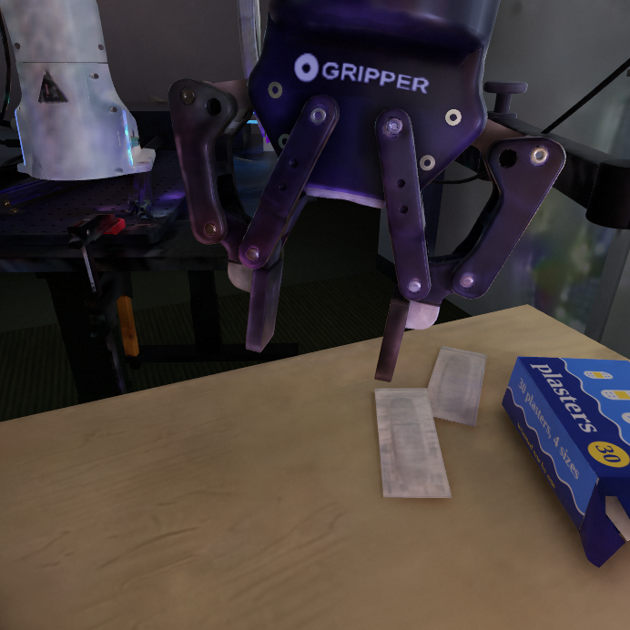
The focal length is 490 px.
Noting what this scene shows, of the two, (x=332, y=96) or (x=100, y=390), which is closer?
(x=332, y=96)

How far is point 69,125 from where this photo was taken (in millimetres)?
645

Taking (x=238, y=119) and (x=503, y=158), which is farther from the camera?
(x=238, y=119)

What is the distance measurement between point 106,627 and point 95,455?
0.11 metres

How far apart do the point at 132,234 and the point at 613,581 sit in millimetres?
576

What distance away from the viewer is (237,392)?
0.34 m

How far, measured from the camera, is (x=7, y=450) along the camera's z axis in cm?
29.2

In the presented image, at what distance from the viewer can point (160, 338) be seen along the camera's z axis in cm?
193.0

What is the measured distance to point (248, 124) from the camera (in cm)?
135.9

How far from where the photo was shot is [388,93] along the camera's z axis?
6.53 inches

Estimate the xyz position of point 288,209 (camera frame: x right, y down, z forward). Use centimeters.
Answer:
(-1.0, -3.8, 18.1)

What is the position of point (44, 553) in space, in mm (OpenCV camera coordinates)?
(-126, 111, 231)

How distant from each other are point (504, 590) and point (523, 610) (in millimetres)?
10

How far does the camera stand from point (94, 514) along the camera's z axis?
25.1cm

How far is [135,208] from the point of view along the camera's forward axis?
68.8 cm

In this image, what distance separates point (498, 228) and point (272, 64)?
9.6 cm

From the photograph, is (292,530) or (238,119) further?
(292,530)
